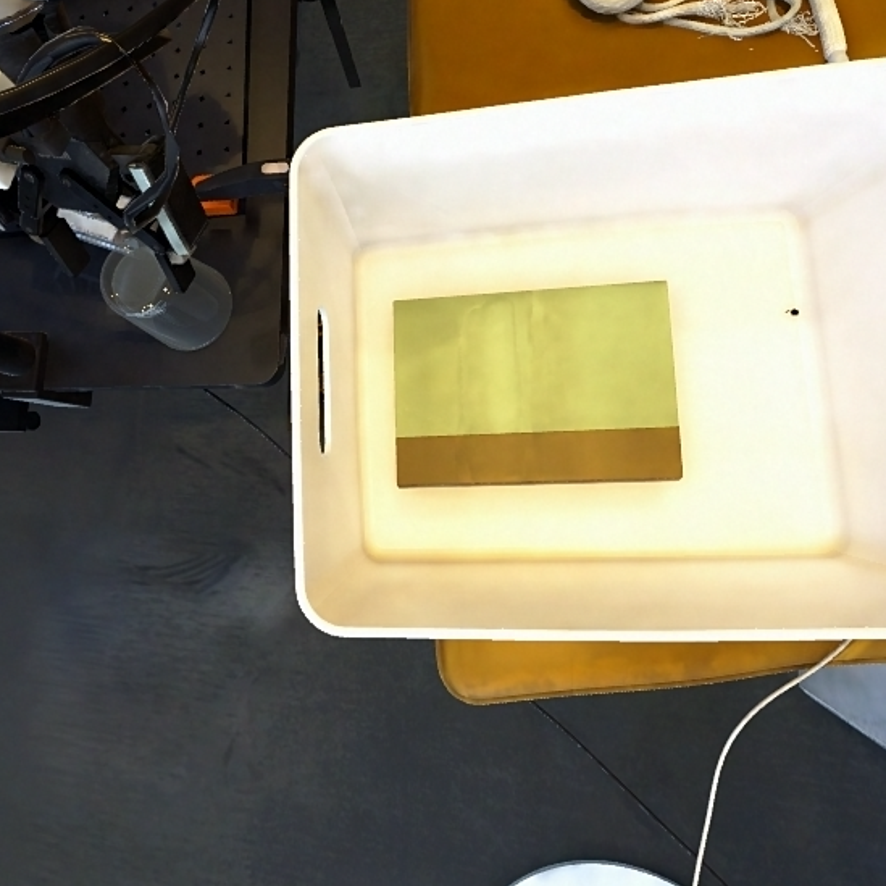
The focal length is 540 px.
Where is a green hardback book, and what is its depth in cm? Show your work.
Position in the image: (581, 371)
Endpoints: (395, 388), (676, 381)
Size in the image = √((676 - 395)² + (388 - 381)²) = 281 px
Actual size ≈ 20.3 cm
Depth = focal length × actual size / size in the image = 540 × 20.3 / 281 = 39.0 cm
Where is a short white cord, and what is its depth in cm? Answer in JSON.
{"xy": [718, 5], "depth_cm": 45.7}
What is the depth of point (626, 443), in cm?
38.9
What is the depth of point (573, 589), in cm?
34.2
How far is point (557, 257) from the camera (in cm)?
44.7
